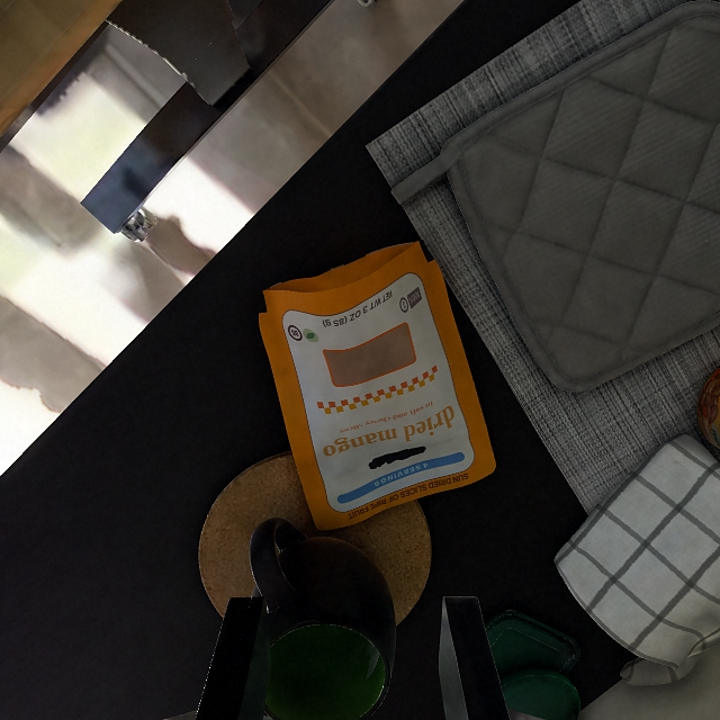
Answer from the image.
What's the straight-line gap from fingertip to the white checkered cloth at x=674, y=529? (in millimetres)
approx. 413 millimetres

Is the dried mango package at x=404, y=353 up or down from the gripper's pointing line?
down

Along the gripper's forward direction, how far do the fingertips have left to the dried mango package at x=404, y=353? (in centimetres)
approx. 28.5 centimetres

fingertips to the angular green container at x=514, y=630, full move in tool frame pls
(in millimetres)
right 131 millimetres, down 309 millimetres, forward 293 millimetres

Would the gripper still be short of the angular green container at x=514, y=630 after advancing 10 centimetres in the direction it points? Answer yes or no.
yes

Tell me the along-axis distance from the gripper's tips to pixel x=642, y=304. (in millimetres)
approx. 327 millimetres

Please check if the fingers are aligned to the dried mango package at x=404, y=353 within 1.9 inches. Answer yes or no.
no

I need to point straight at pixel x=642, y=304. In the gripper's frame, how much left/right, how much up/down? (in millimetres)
right 204 millimetres, down 33 millimetres

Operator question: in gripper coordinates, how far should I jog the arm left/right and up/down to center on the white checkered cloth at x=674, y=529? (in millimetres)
right 236 millimetres, down 193 millimetres

